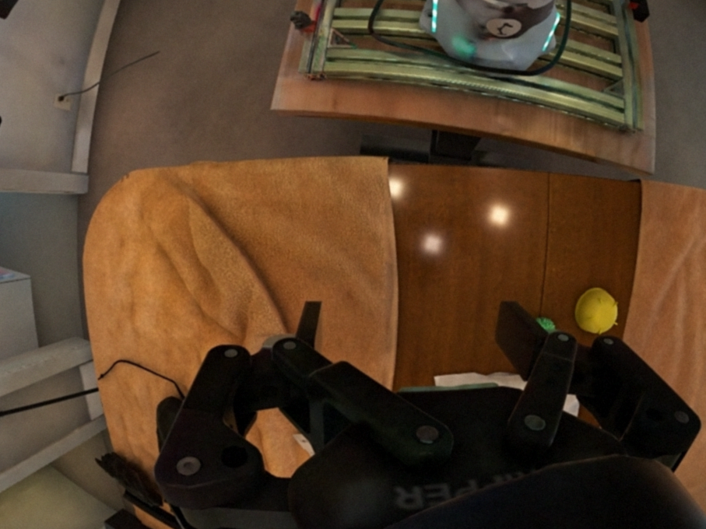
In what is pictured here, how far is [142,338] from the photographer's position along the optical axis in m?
0.523

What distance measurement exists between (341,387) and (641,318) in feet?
1.641

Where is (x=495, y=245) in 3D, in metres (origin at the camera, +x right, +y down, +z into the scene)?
(0.176, -0.023, 0.414)

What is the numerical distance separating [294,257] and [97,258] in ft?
1.330

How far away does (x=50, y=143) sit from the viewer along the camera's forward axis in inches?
45.20

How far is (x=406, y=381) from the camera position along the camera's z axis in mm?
454

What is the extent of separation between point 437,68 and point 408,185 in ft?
0.572

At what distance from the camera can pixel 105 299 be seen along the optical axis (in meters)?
0.535

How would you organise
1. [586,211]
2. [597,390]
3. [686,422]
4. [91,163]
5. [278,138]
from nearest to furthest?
[686,422], [597,390], [586,211], [278,138], [91,163]

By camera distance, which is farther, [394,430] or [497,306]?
[497,306]

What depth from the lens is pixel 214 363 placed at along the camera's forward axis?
0.097 meters

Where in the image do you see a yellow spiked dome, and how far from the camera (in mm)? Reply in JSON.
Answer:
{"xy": [597, 310], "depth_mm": 364}

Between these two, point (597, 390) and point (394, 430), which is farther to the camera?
point (597, 390)

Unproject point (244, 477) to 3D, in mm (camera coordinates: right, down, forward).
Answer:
(-21, 43, 60)

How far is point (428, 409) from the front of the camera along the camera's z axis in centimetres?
8.5

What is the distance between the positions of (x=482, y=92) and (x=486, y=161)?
0.655 m

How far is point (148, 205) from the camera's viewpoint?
0.469 metres

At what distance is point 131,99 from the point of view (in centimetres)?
131.8
